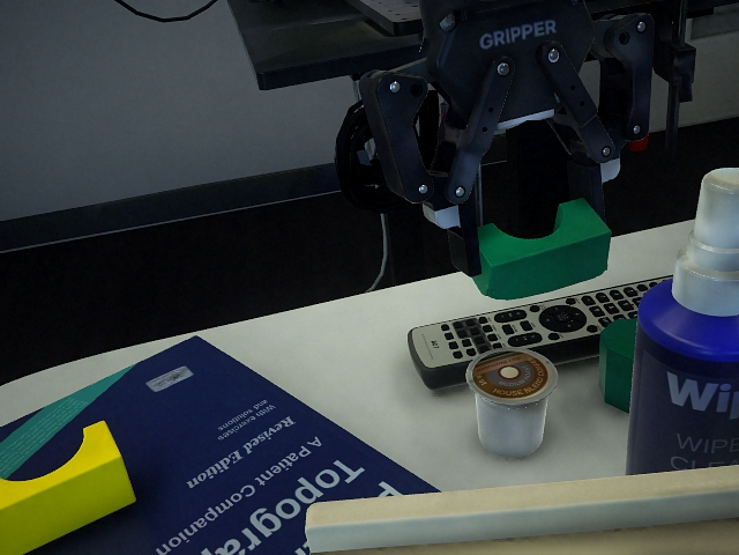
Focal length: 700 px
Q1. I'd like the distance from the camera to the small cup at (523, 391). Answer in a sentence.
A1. The range from the camera to the small cup at (523, 391) is 365 mm.

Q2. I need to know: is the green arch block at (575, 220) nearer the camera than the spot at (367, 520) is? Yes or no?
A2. No.

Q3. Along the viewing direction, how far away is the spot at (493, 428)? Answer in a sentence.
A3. The z-distance from the camera to the spot at (493, 428) is 381 mm.

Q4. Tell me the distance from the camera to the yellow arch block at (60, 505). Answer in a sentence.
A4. The photo places the yellow arch block at (60, 505) at a depth of 301 mm.

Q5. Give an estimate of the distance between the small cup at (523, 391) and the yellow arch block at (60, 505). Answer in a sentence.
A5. distance from the small cup at (523, 391) to the yellow arch block at (60, 505) is roughly 225 mm

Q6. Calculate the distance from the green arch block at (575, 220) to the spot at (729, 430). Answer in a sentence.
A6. As the crow flies, the green arch block at (575, 220) to the spot at (729, 430) is 129 mm.

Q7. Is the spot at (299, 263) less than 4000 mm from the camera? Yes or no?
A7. Yes.

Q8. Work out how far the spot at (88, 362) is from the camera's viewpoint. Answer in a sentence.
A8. The scene depth at the spot at (88, 362) is 526 mm.

